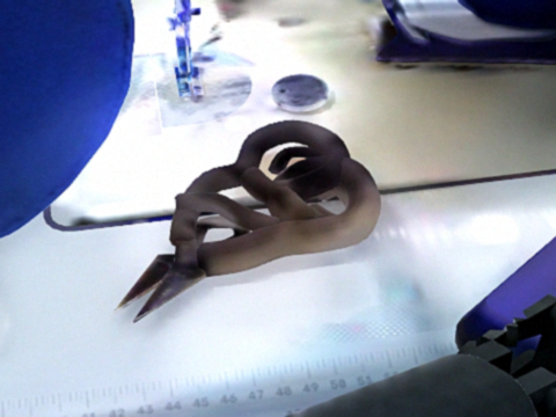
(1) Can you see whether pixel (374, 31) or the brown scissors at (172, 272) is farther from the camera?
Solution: pixel (374, 31)
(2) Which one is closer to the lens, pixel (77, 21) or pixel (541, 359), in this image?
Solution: Pretty sure it's pixel (541, 359).
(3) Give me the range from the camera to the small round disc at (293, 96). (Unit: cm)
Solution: Looks like 65.5 cm.
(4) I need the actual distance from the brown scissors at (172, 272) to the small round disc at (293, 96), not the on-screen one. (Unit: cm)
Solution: Roughly 12.8 cm.
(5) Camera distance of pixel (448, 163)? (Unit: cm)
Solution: I'd estimate 62.0 cm.
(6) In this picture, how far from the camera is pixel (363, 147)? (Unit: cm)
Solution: 63.1 cm or so.
